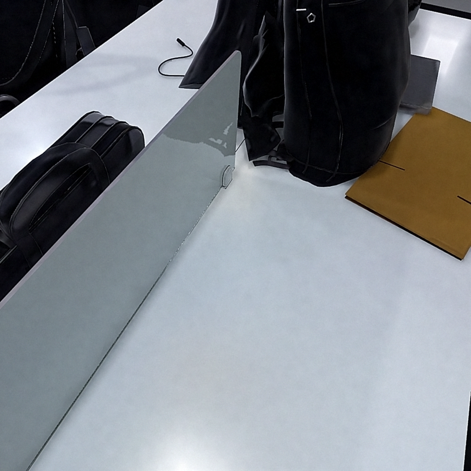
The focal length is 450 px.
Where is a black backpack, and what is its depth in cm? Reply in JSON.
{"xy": [337, 63], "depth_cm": 83.4}
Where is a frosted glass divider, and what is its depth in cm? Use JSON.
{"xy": [158, 213], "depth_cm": 75.0}
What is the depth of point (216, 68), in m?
1.074
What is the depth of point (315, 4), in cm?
80.2
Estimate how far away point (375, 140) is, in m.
0.976
